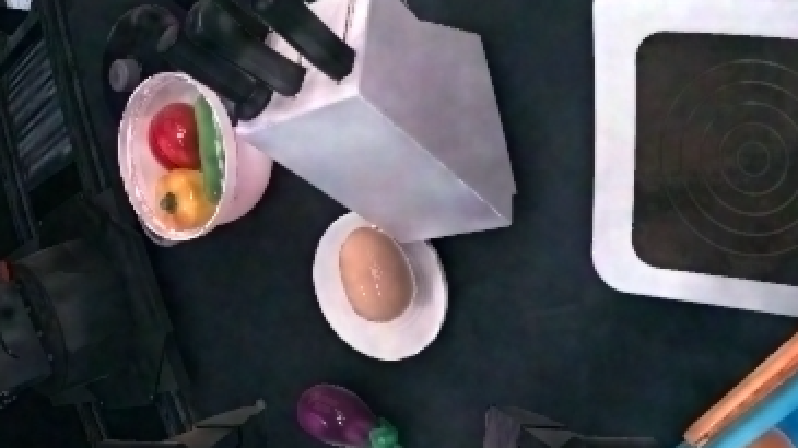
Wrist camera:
Operator: Should you shift left or right to be lined up with the white toy induction cooker at (794, 191)? Answer in JSON.
Robot: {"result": "right"}
Operator: What horizontal-and-vertical displacement aligns the gripper with the purple eggplant at (359, 429), in inches? Answer in JSON. Use signs: + is left and down.
Robot: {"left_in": 0.5, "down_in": 3.6}
Operator: Gripper needs to face the grey block at (394, 169). What's the shift across and up/down, in inches? Answer in JSON. Positive means left and down.
Robot: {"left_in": -0.3, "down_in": -3.1}
Operator: Distance between end-effector fingertips and the egg at (377, 263), in inches? Answer in JSON.
Robot: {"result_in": 7.4}
Operator: How far off is the spot at (357, 5) from the hand's fingertips, in inches? Answer in JSON.
Robot: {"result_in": 6.8}
